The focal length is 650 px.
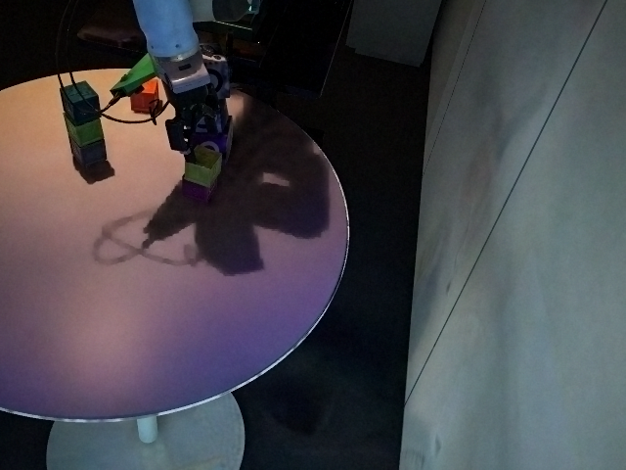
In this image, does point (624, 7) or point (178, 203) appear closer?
point (624, 7)

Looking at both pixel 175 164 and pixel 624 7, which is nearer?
pixel 624 7

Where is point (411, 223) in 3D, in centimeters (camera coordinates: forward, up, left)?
(288.4, 5.0, -43.6)

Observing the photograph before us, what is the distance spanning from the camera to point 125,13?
1.801m

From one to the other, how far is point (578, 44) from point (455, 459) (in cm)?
93.7

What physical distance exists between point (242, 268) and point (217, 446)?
41.54 inches

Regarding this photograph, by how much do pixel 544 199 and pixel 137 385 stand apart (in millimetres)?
831

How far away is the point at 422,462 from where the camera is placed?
1.821 meters

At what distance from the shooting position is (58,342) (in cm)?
107.0

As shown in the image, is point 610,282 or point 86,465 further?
point 86,465

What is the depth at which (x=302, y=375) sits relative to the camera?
2.305 meters

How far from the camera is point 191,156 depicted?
1.208 meters

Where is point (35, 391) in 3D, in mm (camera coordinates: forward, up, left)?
(1009, -242, 430)

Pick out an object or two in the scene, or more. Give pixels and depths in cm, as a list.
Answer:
- green block (80, 137): 129.0 cm
- grey block (95, 157): 134.4 cm

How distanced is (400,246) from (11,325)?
1920 mm

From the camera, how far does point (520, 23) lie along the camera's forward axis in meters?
1.792

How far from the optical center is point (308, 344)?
2395 mm

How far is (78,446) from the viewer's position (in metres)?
2.015
